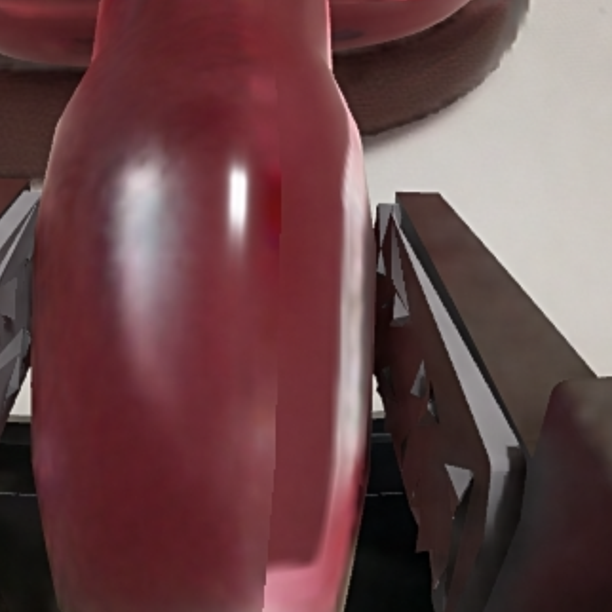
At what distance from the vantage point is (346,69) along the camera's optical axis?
0.186 meters

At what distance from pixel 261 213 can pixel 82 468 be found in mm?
22

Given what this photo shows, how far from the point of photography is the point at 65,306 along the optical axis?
0.174 ft

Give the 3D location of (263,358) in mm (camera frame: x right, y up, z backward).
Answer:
(-3, -4, -51)

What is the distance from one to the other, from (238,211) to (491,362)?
0.021 m

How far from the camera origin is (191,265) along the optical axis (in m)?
0.051

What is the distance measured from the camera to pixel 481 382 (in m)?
0.043

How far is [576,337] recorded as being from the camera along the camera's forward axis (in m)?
0.167

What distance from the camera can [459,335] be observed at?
48 millimetres

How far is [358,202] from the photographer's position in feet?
0.198

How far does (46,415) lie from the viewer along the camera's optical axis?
0.053 m

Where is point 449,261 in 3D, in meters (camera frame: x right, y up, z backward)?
(0.011, 0.003, -0.057)
